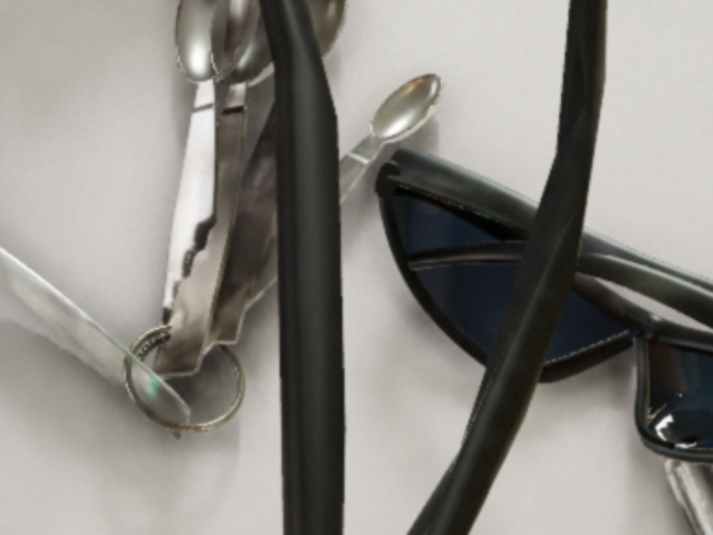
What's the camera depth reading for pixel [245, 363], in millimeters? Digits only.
515
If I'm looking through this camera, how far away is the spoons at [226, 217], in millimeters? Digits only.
517
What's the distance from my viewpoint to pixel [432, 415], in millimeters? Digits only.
511
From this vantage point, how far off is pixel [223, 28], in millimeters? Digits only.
558
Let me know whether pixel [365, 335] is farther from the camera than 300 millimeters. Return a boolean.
True
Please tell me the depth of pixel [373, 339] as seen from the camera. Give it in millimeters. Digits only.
520
